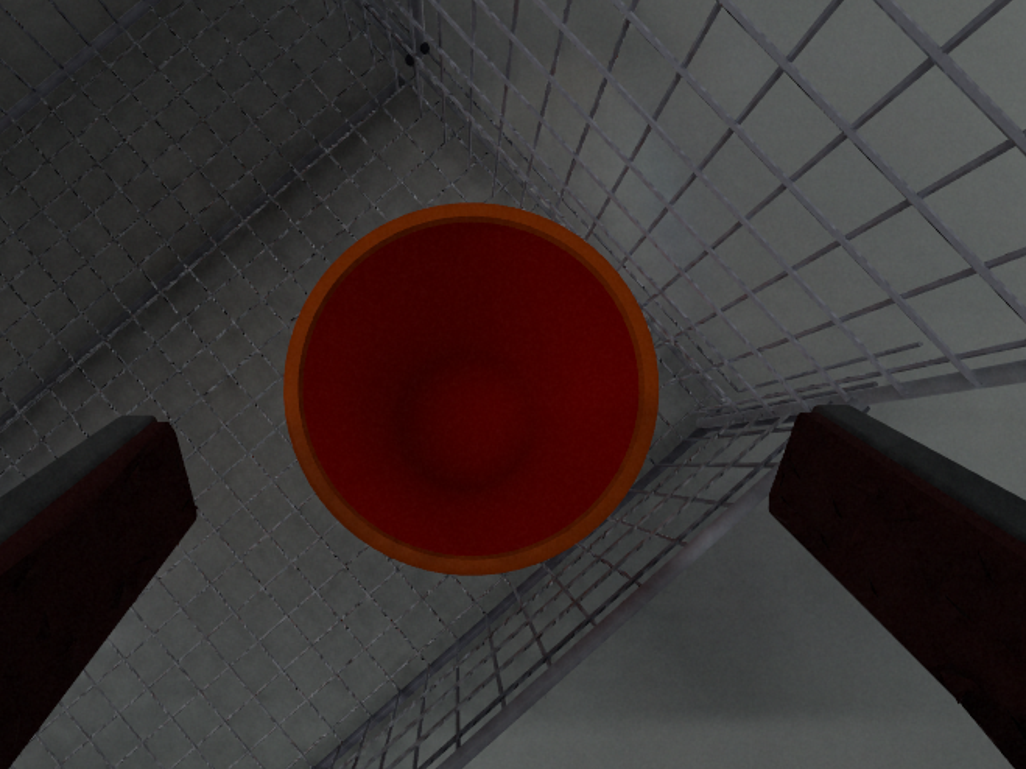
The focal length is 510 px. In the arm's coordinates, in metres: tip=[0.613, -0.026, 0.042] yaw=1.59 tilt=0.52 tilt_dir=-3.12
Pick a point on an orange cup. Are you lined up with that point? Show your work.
Orange cup: pixel (439, 324)
Spot straight below the gripper: (466, 465)
Offset right in the image ≈ -0.008 m
Offset up in the image ≈ 0.041 m
Image right, in the arm's axes = (cos(yaw), sin(yaw)) = (cos(1.59), sin(1.59)) = (-0.019, 1.000)
Image up, in the arm's axes = (-sin(yaw), cos(yaw)) = (-1.000, -0.019)
Move = offset right * image right + offset up * image up = -0.008 * (-0.019, 1.000) + 0.041 * (-1.000, -0.019) = (-0.041, -0.009) m
Target = tip + move = (0.613, -0.026) + (-0.041, -0.009) = (0.572, -0.035) m
Distance to move = sqrt((-0.041)^2 + (-0.009)^2) = 0.042 m
Lined up (within 0.02 m)? 0.042 >= 0.02, so no
